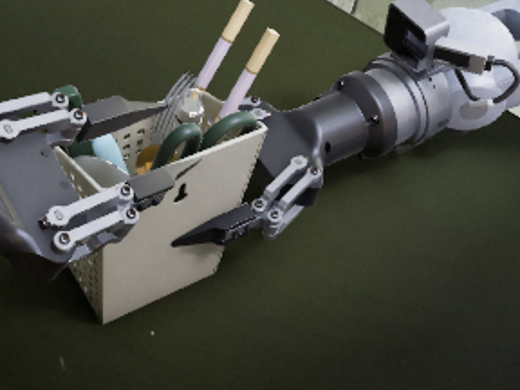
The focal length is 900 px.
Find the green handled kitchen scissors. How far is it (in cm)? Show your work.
Position in the image: (199, 143)
Endpoints: (157, 150), (254, 114)
Size in the image = sqrt((254 - 157)**2 + (150 - 114)**2) = 103 px
Physical size ~ 6.6 cm
Depth = focal length * physical size / size in the image = 900 * 6.6 / 103 = 57.7 cm
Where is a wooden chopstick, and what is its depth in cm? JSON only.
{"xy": [235, 102], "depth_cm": 57.8}
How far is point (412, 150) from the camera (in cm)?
79.3
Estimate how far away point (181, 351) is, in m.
0.636
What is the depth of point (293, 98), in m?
0.820
